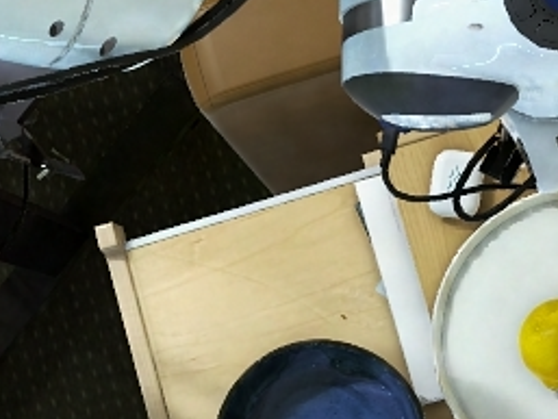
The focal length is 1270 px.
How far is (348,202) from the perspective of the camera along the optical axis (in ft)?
3.947

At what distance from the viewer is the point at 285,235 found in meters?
1.208

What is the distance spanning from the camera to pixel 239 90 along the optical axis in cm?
123.2

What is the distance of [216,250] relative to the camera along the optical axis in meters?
1.216

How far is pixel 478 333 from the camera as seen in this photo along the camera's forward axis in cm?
112.5

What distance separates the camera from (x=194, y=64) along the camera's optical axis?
1.248 metres

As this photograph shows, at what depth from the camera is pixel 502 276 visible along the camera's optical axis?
112.9cm

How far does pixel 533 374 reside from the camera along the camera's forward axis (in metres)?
1.092

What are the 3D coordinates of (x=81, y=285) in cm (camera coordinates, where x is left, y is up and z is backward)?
(30.5, -11.7, -194.8)

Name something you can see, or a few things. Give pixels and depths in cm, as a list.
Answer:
- yellow lemon [548,333]: 105.7 cm

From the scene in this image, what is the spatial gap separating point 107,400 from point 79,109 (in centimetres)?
45.6

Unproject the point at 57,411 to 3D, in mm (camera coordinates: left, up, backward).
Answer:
(340, -310, -1926)
